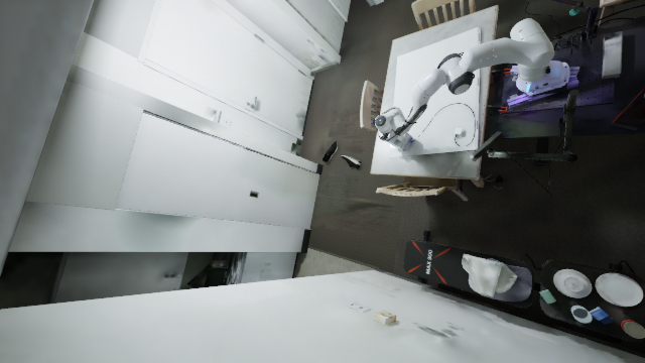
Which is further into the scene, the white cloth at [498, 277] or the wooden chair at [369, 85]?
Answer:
The wooden chair.
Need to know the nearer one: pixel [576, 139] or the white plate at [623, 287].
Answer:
The white plate at [623, 287].
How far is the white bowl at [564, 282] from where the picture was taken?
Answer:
1.37 m.
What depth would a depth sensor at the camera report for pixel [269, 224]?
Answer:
2.79 m.
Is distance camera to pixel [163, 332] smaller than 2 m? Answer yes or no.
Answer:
Yes.
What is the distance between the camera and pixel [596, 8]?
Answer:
1.22 m.
